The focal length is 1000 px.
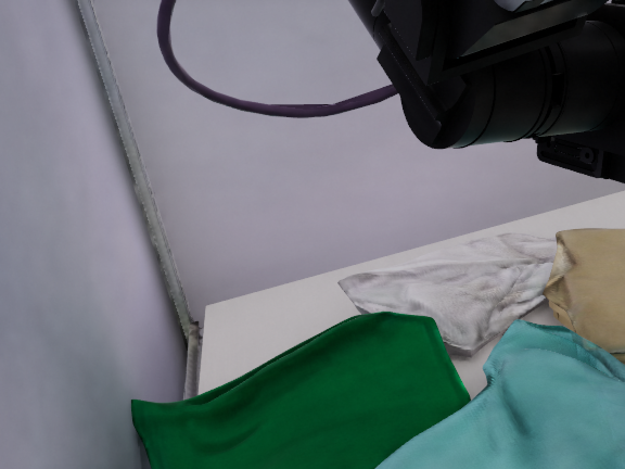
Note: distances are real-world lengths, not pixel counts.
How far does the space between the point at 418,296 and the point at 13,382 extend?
1.325ft

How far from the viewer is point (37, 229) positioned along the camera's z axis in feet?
2.15

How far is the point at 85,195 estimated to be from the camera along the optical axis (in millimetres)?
823

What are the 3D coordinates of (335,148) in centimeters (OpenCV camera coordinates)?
(2.6, -9.5, 110.0)

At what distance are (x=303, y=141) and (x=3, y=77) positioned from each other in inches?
18.22

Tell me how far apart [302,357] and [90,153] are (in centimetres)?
27.0

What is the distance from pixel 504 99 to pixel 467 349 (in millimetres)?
391

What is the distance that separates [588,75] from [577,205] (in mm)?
638

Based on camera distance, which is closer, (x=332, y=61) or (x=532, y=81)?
(x=532, y=81)

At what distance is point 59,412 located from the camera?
1.961 ft

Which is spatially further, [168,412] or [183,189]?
[183,189]

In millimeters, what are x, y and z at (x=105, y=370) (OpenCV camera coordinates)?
(-151, 99, 735)

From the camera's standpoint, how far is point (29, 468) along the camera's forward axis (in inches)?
20.57

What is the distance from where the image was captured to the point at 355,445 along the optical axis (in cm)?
70.8

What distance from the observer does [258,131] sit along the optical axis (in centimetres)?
108.7

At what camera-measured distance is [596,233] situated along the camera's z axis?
2.961 ft

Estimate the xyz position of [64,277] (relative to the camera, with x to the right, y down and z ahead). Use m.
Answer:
(-0.170, 0.029, 0.692)

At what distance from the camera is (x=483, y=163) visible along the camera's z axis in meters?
1.12

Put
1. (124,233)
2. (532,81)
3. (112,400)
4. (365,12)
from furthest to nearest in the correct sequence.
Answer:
(124,233)
(112,400)
(365,12)
(532,81)

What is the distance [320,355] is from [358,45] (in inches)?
16.06

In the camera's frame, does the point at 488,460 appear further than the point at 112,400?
No

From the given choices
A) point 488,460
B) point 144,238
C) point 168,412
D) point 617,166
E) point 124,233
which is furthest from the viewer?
point 144,238

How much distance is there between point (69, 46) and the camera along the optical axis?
0.93m
